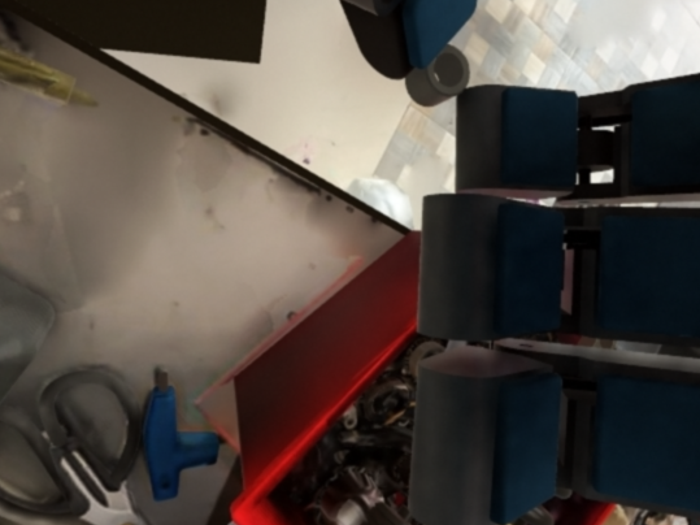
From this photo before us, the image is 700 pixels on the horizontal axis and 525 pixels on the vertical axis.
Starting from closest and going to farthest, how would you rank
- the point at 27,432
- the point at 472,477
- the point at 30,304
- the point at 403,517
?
1. the point at 472,477
2. the point at 403,517
3. the point at 30,304
4. the point at 27,432

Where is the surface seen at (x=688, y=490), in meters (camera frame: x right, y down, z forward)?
(0.060, 0.040, 0.085)

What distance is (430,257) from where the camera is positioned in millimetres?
80

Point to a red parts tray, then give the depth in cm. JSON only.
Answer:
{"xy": [313, 354], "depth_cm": 31.0}

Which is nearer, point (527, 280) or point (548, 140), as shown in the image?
point (527, 280)

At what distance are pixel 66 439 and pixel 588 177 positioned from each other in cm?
34.3

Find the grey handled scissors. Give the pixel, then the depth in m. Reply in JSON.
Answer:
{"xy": [94, 497], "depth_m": 0.327}

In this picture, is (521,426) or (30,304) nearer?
(521,426)

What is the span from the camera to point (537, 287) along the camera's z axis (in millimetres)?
83

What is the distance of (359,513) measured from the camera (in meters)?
0.302

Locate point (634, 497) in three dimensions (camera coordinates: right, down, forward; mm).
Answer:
(52, 43, 88)

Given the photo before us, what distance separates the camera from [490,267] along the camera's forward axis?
0.078m

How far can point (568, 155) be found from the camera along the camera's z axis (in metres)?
0.109

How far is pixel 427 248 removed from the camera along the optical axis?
0.266ft

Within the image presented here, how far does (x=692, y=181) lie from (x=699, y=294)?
0.095ft

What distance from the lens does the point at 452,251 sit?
0.255 feet

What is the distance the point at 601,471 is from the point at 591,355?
0.022 m

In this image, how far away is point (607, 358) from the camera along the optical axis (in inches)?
3.78

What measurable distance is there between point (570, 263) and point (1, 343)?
26.3 cm
